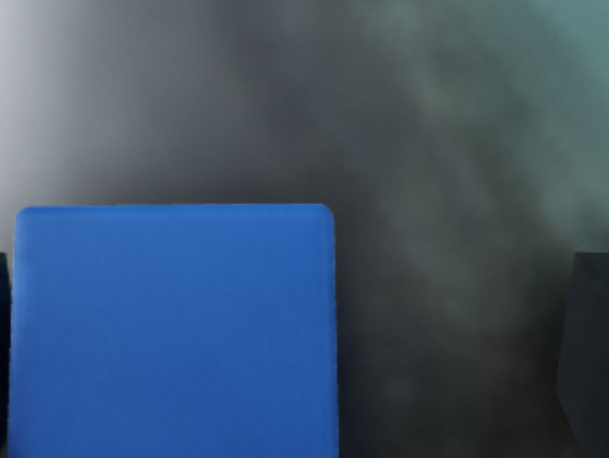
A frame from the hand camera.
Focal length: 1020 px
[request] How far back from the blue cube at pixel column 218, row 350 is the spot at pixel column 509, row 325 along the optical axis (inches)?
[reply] Roughly 1.4 in.
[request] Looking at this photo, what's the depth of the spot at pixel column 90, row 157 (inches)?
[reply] Around 5.6 in.
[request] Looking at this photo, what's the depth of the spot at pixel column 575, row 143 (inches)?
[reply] Maybe 5.7 in.
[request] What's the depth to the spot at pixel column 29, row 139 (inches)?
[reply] It's roughly 5.6 in from the lens.
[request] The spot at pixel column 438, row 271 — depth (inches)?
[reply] Close to 5.6 in.
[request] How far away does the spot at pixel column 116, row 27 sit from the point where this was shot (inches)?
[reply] Around 5.7 in.
